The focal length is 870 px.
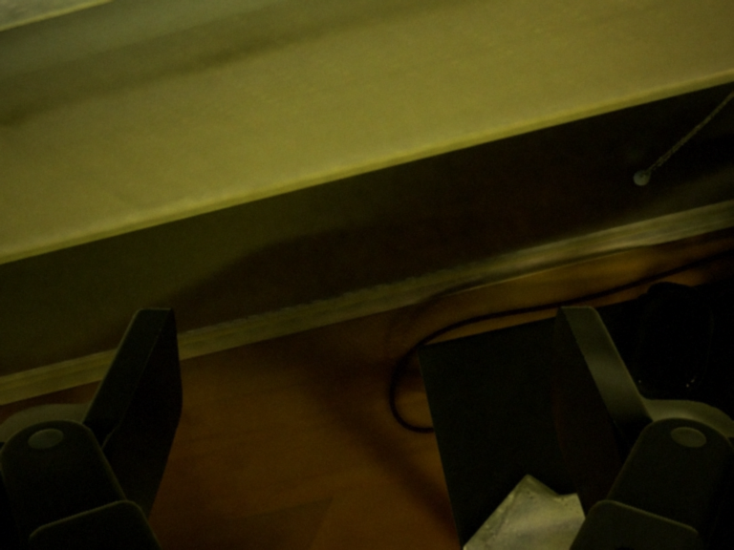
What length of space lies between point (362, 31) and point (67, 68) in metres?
0.128

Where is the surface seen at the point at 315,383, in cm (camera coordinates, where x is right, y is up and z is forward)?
(-7.0, -14.9, 119.8)

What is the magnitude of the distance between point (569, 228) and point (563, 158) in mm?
384

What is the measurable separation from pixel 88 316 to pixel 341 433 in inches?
18.32

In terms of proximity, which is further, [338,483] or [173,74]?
[338,483]

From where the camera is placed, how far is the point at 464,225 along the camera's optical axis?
808 mm

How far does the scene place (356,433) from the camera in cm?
118.5

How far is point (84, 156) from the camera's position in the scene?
37.1 cm

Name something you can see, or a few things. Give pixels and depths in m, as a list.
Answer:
- lamp cord (587, 297): 1.171 m

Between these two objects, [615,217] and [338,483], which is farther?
[338,483]

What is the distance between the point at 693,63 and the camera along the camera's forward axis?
352 millimetres

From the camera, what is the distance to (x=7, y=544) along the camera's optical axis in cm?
11.0

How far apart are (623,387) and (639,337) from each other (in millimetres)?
393

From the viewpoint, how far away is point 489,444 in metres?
0.522

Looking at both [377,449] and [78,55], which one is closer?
[78,55]

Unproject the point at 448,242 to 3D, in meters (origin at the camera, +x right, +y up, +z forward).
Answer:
(0.083, 0.033, 0.883)

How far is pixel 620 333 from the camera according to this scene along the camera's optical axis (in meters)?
0.523

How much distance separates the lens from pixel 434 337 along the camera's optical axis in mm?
1185
